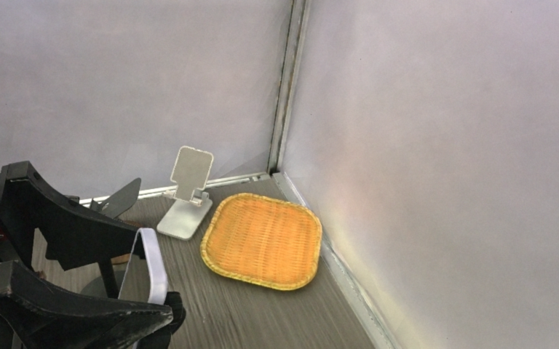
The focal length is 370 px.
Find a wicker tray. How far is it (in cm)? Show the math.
Position in the image: (250, 238)
Edge pixels: (207, 227), (319, 255)
Span in pixels = sqrt((319 - 207)^2 + (255 - 227)^2) = 115 px
Actual span ≈ 20.1 cm
Depth = focal length * actual span / span in pixels = 370 * 20.1 / 115 = 64.7 cm
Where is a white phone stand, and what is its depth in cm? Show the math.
Position in the image: (188, 201)
Edge pixels: (174, 236), (203, 150)
Span in pixels = sqrt((203 - 174)^2 + (236 - 150)^2) = 91 px
Actual span ≈ 16.0 cm
Depth = focal length * actual span / span in pixels = 370 * 16.0 / 91 = 65.1 cm
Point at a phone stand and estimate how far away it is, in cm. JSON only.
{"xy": [122, 199], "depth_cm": 57.9}
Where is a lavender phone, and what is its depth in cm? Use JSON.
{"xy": [140, 276], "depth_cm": 29.7}
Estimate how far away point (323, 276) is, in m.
0.644
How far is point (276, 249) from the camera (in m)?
0.673
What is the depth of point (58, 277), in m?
0.573
